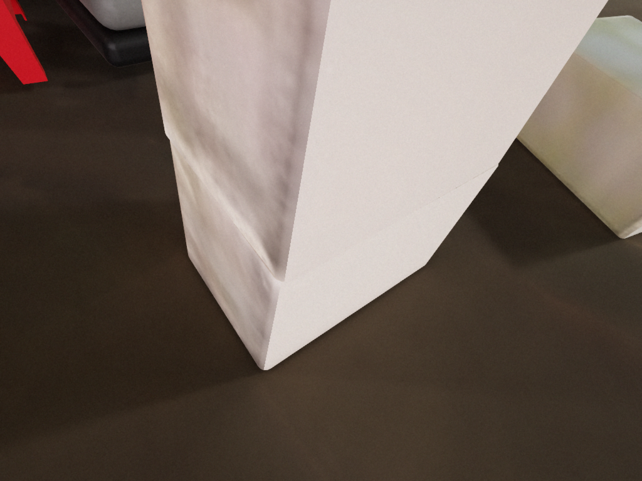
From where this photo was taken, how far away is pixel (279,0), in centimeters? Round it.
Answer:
18
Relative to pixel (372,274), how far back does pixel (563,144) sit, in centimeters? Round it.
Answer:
38
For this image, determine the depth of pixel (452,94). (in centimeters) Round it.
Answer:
28
